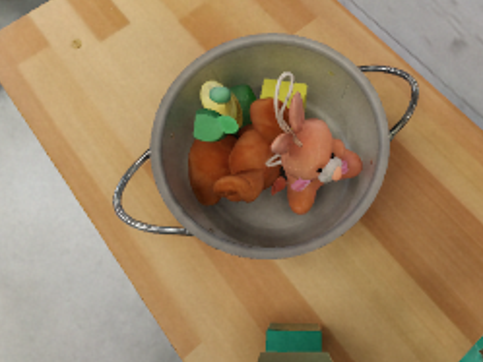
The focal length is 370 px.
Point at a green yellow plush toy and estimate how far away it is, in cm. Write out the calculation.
Location: (220, 115)
Edges: (222, 139), (228, 89)
Size in the image = √((228 − 222)² + (139 − 89)²) = 50 px
True size ≈ 3.0 cm
Depth = focal length × true size ÷ size in the image = 370 × 3.0 ÷ 50 = 22.2 cm
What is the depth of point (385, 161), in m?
0.194
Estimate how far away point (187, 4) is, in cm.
30.7
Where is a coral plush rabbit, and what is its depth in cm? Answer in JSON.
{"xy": [305, 150], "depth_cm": 19.7}
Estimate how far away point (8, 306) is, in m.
0.752
